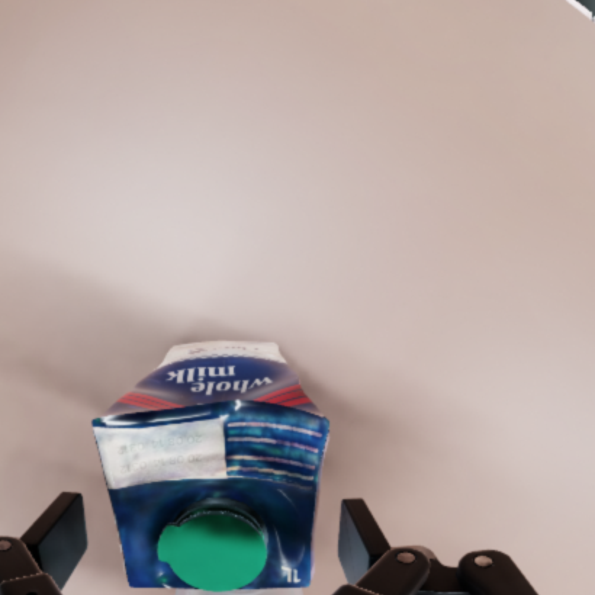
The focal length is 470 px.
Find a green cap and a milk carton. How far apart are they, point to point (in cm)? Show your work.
Green cap: at (205, 552), depth: about 13.7 cm
Milk carton: at (202, 438), depth: about 13.2 cm
Gap across the image: about 4.0 cm
Depth gap = 13.7 - 13.2 = 0.5 cm
Total distance = sqrt(gap across the image^2 + depth gap^2) = sqrt(4.0^2 + 0.5^2) = 4.0 cm
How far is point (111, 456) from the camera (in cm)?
12.8
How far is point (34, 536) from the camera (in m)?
0.109
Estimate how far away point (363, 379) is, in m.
0.331
